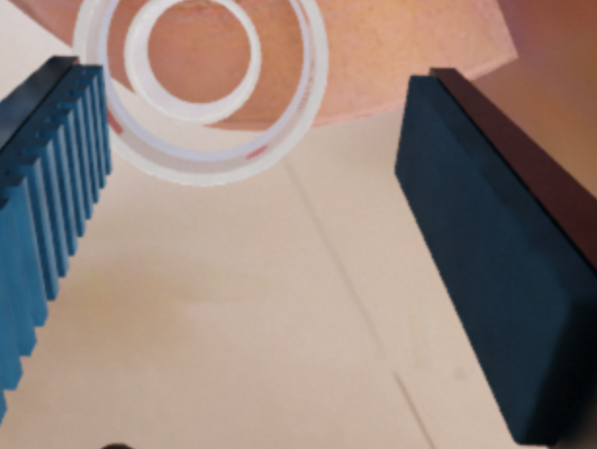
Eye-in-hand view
Which is the closer of the two, the white ring at 205,115 or the spot at pixel 578,199?
Answer: The spot at pixel 578,199
Which one is more distant from the lens: the spot at pixel 111,6 or the spot at pixel 65,185?
Answer: The spot at pixel 111,6
Is the camera closer to the spot at pixel 98,90 than to the spot at pixel 594,339? Return a boolean.
Answer: False
From where this photo was taken, how far away is the spot at pixel 570,418?
Answer: 5.0 centimetres
Range to the spot at pixel 271,127?
Answer: 23.6 centimetres
If I drew a straight line from the spot at pixel 271,127 to the spot at pixel 98,90, how long would it be?
Answer: 15.9 centimetres
How far apart are the spot at pixel 65,185 and the white ring at 205,115 in real space, point to point?
Answer: 14.3 centimetres
